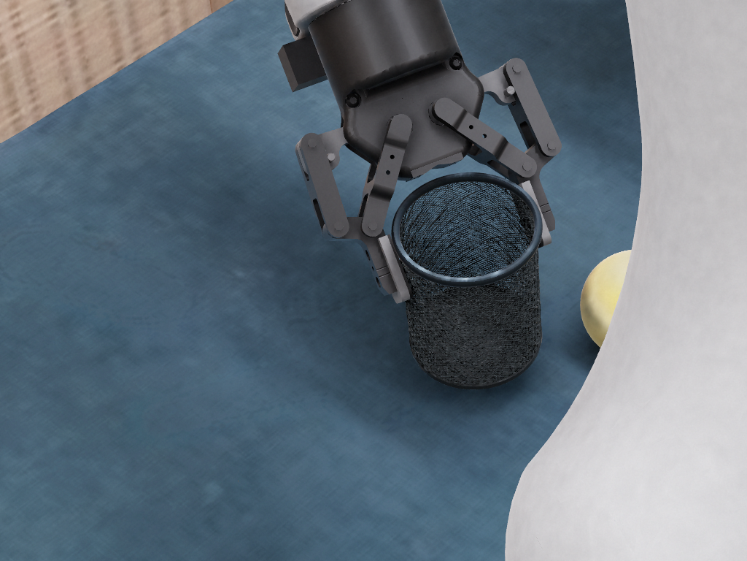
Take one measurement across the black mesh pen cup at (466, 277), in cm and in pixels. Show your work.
True size ≈ 12.5 cm
Edge pixels: (466, 172), (466, 389)
Size in the image = 389 − 172 = 217 px
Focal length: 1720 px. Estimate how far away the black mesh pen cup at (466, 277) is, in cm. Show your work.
Distance = focal length × true size / size in the image = 1720 × 12.5 / 217 = 99.1 cm
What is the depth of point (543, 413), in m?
1.007
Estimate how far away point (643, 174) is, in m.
0.496
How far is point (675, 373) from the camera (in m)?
0.468
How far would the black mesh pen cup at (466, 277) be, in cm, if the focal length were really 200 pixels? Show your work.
Distance = focal length × true size / size in the image = 200 × 12.5 / 217 = 11.5 cm
